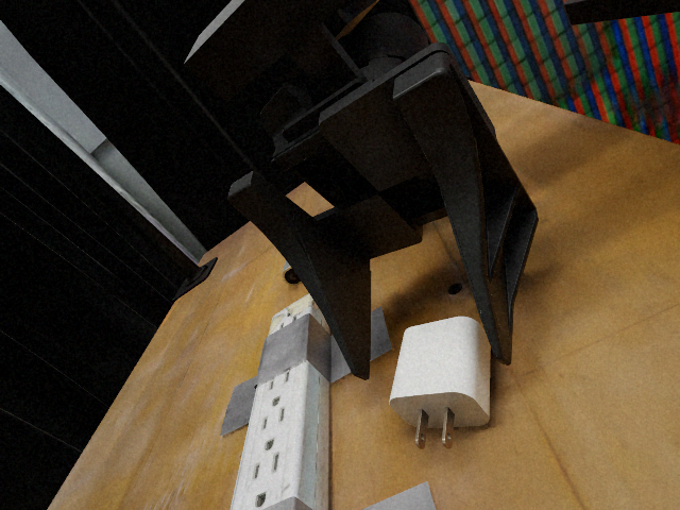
1. When you look at this picture and think about how far things are from the camera, which would you say is nearer, the white charging adapter at (455,373) or pixel (284,429)?
the white charging adapter at (455,373)
2. Quick one: depth of the white power strip at (292,419)?
209 mm
3. Assess if pixel (476,192) is at a larger distance from the camera than the duct tape at (289,349). (yes/no)
no
4. How far is pixel (647,340) from where the picture was taken?
155 mm
5. Of pixel (273,326) and pixel (426,497), which lies nearer to the camera?
pixel (426,497)
6. From the camera, how far is pixel (506,452)?
157 mm
7. What is the distance between the camera and pixel (10,286)?
526 mm
